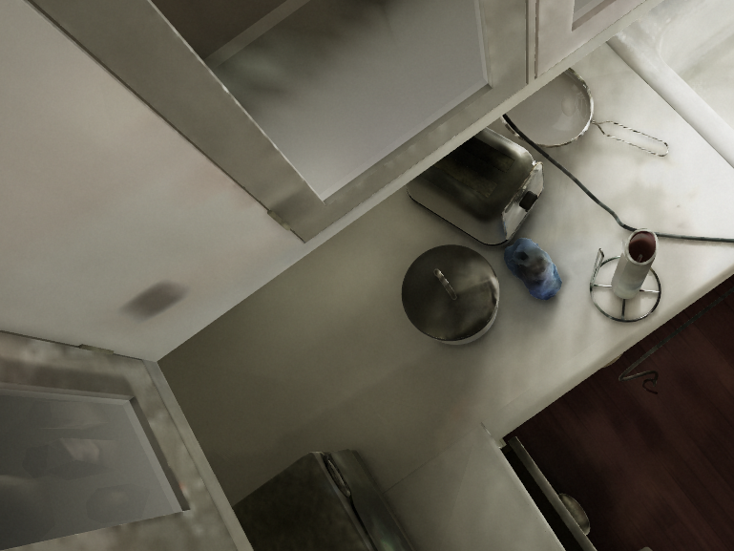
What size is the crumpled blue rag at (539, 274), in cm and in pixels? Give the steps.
True size ≈ 12.1 cm
Edges: (512, 244), (556, 293)
Size in pixels = √((556 − 512)² + (293 − 244)²) = 66 px
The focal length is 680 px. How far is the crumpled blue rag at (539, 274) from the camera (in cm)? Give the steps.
Depth = focal length × true size ÷ size in pixels = 680 × 12.1 ÷ 66 = 124.7 cm
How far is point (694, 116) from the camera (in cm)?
132.0
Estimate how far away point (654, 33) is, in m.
1.393
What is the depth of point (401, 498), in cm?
124.3
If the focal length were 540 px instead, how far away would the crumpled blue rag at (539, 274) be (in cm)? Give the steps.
Depth = focal length × true size ÷ size in pixels = 540 × 12.1 ÷ 66 = 99.0 cm
